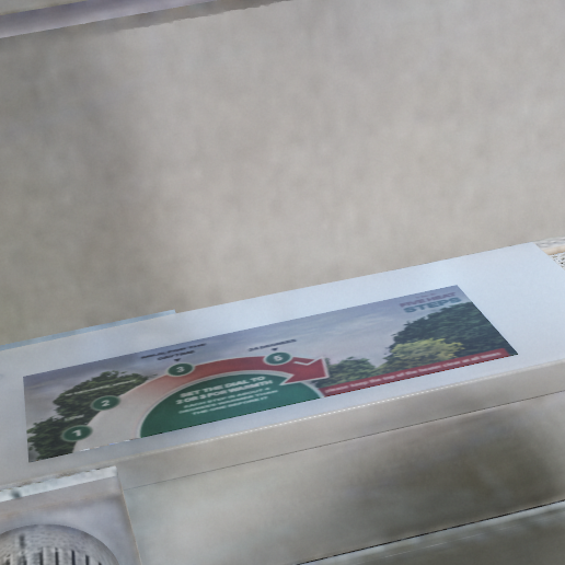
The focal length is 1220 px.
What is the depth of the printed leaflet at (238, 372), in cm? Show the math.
Physical size ≈ 20.2 cm
Edge pixels: (26, 419), (486, 318)
Apparent size = √((486 - 26)² + (419 - 318)²) = 471 px
Distance = focal length × physical size / apparent size = 1220 × 20.2 / 471 = 52.3 cm
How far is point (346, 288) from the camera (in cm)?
58.3
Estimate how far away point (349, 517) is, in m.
0.510
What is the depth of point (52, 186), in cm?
54.7
